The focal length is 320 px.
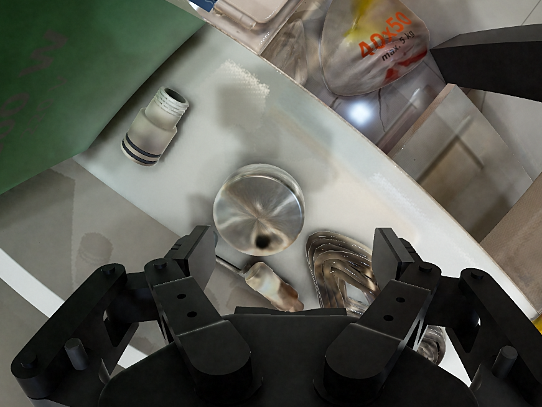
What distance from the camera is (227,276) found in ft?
0.727

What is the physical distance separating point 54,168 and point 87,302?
146 mm

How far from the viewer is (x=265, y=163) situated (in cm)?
19.9

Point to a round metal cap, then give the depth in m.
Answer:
(263, 214), 0.191 m

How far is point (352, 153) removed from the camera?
19.2 cm

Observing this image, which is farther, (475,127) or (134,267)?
(475,127)

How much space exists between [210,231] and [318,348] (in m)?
0.088

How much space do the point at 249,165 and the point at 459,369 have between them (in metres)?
0.294

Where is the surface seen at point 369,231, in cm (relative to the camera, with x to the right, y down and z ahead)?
(6.7, 1.9, 21.2)

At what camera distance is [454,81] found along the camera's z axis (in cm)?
88.7

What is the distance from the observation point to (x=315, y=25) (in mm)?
941

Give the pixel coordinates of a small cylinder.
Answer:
[283, 290]

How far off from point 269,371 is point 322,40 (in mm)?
1029

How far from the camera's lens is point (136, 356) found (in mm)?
135

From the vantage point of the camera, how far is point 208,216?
21.6 centimetres

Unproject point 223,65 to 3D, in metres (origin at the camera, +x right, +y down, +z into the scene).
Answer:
(-0.029, -0.081, 0.177)

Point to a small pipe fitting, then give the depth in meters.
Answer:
(155, 123), 0.170 meters

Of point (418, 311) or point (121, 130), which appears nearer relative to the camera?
point (418, 311)

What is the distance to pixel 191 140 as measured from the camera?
0.197m

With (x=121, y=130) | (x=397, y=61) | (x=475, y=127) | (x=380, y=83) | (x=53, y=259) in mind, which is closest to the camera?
(x=53, y=259)
